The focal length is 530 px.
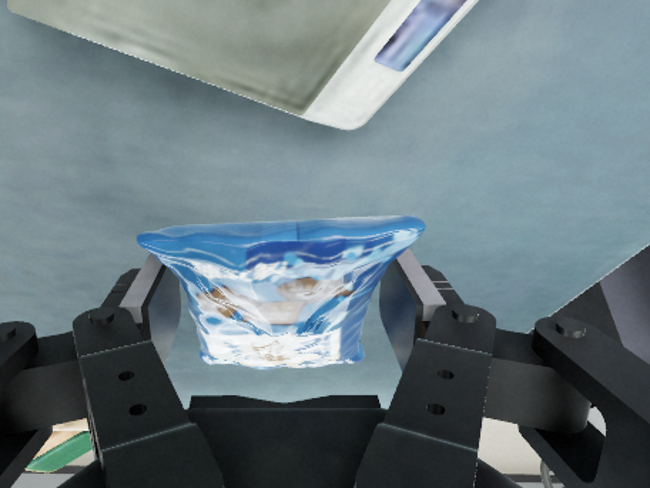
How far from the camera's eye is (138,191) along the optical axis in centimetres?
25.0

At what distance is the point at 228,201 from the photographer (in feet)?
0.860

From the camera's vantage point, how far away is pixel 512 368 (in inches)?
4.26

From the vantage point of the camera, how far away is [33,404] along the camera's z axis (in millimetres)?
100

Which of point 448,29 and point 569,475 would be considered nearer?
point 569,475

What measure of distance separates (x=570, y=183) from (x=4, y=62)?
0.250m

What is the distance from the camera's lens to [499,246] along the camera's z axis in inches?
12.40

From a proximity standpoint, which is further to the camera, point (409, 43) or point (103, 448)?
point (409, 43)

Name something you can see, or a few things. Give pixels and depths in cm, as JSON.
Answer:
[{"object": "blue snack packet", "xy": [311, 306], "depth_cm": 14.4}]

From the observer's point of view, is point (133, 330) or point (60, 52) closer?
point (133, 330)

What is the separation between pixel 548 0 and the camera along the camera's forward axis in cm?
18.0

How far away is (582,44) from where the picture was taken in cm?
19.6

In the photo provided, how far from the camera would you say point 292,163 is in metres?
0.240

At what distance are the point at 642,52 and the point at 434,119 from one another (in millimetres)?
72

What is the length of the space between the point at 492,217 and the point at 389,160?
7.7 centimetres

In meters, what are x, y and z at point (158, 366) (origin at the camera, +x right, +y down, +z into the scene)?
(-0.027, 0.020, 0.083)

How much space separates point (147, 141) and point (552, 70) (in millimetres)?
161

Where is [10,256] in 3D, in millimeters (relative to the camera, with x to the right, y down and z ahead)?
(-187, 7, 295)
